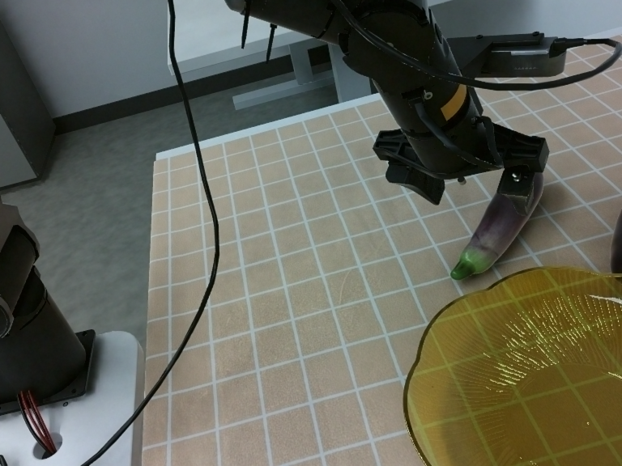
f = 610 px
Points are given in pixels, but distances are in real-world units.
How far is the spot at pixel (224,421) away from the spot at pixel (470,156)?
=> ~28.9 centimetres.
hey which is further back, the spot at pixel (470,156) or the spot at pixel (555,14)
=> The spot at pixel (555,14).
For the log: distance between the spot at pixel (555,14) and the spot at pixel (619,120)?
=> ~59.9 centimetres.
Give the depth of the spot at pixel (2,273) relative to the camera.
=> ~48.4 centimetres.
